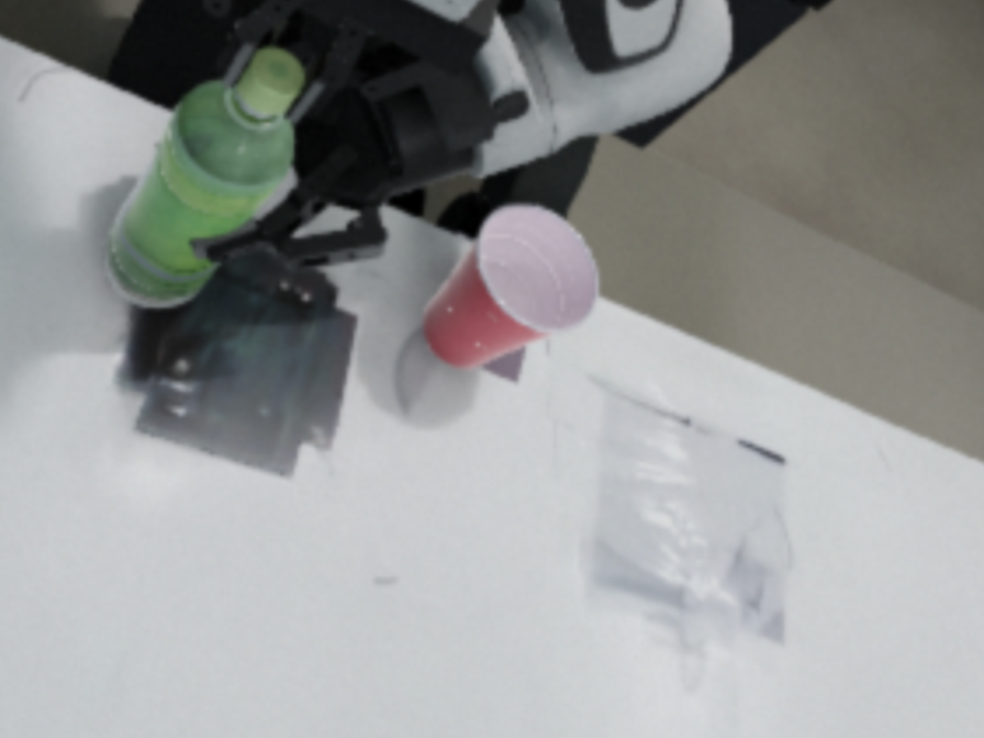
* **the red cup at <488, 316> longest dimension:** 125 millimetres
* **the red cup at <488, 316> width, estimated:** 85 millimetres
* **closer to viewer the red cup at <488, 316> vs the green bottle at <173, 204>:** the green bottle
